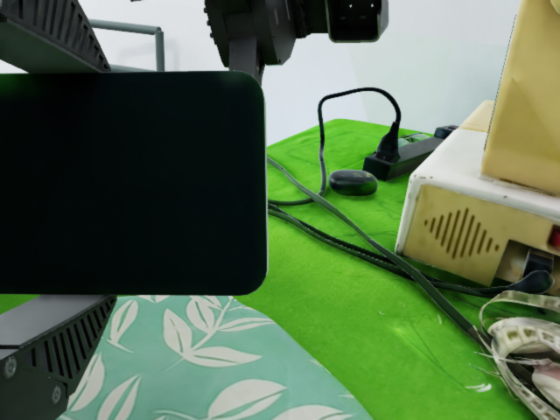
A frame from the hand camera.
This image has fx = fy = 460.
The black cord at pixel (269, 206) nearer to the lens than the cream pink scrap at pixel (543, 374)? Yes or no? No.
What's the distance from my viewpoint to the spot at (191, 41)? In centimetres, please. Approximately 128.1 cm.
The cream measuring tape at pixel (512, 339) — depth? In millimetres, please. Approximately 296 mm.
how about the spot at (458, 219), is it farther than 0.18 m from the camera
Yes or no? Yes.
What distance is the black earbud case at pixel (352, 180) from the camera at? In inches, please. Approximately 20.6 in.
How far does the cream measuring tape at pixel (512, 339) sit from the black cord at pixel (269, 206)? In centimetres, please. Approximately 26.4 cm.
